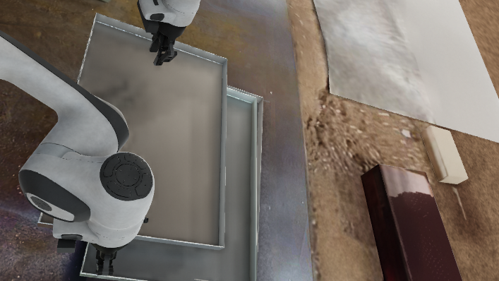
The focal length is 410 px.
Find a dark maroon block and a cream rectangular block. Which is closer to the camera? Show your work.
Dark maroon block: at (397, 198), depth ≈ 130.8 cm
Cream rectangular block: at (437, 150), depth ≈ 163.1 cm
Depths: 130.8 < 163.1
Closer: dark maroon block
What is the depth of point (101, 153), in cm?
59.8
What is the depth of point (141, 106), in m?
1.098
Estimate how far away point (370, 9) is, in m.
2.059
